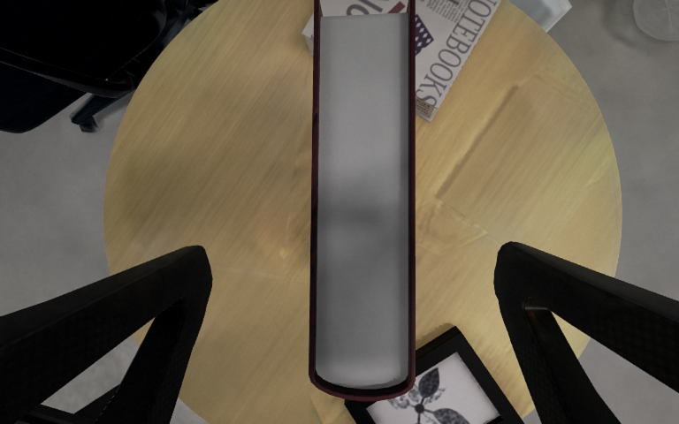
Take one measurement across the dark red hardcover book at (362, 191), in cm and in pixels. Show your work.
Real span ≈ 16.0 cm
Edges: (362, 15), (362, 401)
Span in pixels = 401 - 15 = 386 px
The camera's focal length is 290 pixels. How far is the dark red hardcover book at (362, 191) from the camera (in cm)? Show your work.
Distance from the camera = focal length * real span / span in pixels = 290 * 16.0 / 386 = 12.0 cm
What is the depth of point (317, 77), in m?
0.12
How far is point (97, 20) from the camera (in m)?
0.64
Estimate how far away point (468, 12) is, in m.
0.30
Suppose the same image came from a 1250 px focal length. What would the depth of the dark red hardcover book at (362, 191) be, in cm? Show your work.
Distance from the camera = focal length * real span / span in pixels = 1250 * 16.0 / 386 = 51.8 cm
